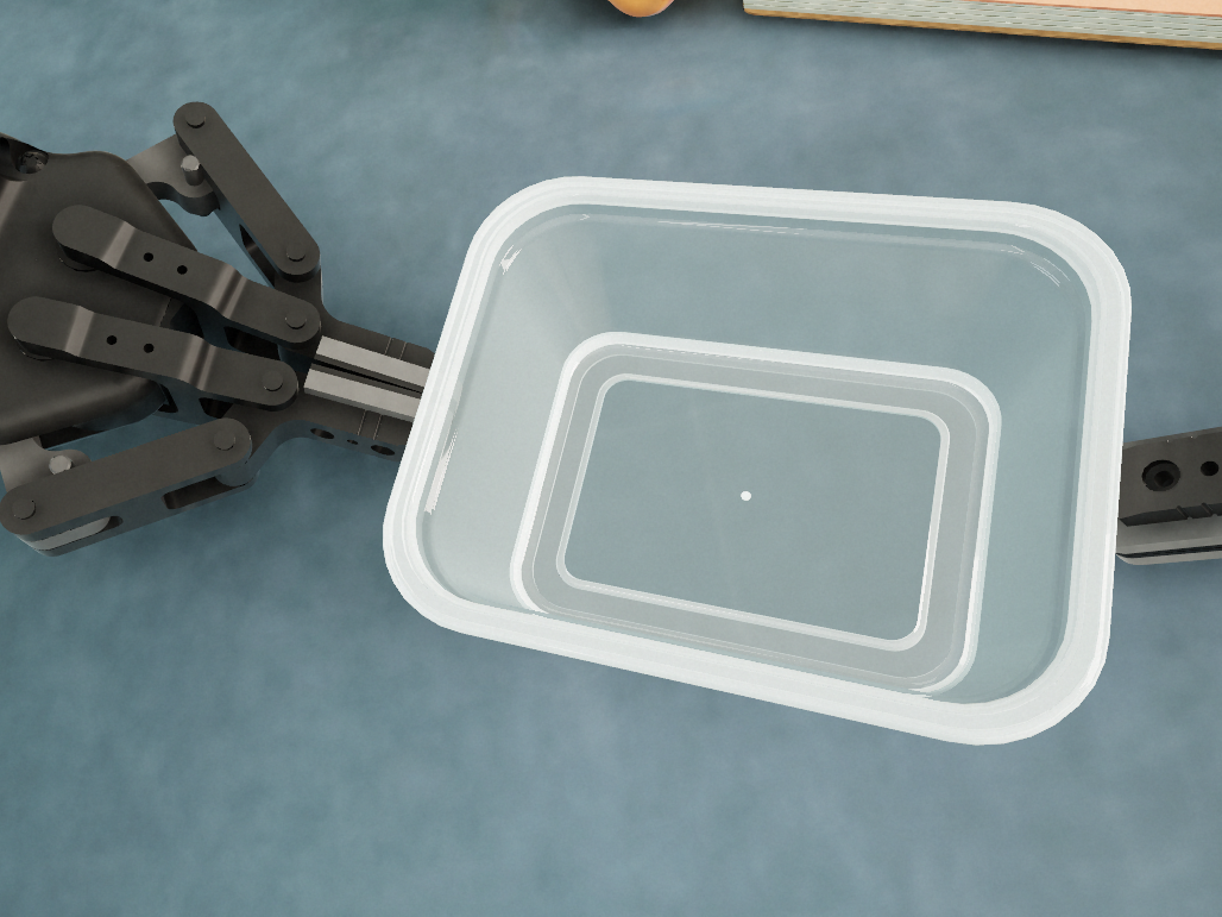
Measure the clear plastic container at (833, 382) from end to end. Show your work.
Real size ~ 14.4 cm
Edges: (410, 434), (1119, 481)
Size in the image = sqrt((1119 - 410)**2 + (481 - 434)**2) = 711 px
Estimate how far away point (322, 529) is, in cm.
30.4
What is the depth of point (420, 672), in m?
0.279
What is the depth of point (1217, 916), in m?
0.213
